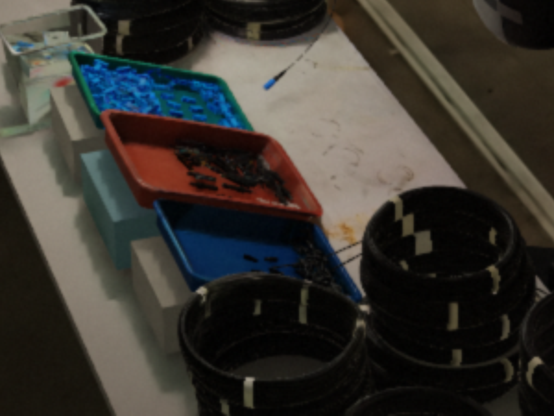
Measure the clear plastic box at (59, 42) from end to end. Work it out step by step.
Real size ≈ 19.1 cm
Edge pixels: (5, 56), (106, 31)
Size in pixels = √((106 − 5)² + (56 − 31)²) = 104 px
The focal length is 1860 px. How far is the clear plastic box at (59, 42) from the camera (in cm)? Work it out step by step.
Depth = focal length × real size / size in pixels = 1860 × 19.1 / 104 = 341.6 cm
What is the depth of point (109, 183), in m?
3.13
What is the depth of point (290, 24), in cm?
371.9
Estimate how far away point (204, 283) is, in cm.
285.1
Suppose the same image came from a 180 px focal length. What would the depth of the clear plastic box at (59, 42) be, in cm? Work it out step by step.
Depth = focal length × real size / size in pixels = 180 × 19.1 / 104 = 33.1 cm
